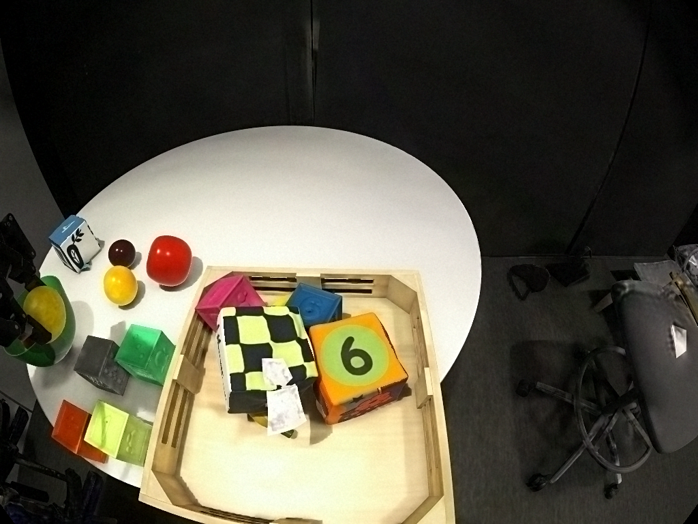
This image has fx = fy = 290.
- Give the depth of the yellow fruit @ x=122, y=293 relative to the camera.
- ~342 mm.
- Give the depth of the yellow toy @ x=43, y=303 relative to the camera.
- ~170 mm.
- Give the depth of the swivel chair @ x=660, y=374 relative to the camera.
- ~395 mm.
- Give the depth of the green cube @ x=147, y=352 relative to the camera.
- ~268 mm.
